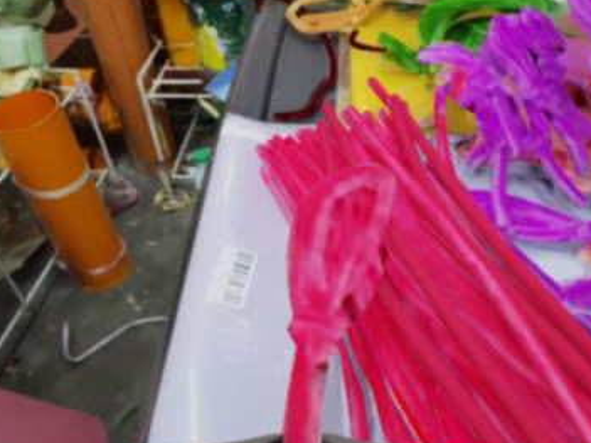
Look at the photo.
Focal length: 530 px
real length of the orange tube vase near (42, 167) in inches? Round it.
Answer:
About 14 inches
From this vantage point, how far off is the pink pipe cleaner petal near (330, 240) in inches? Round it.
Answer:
About 7 inches
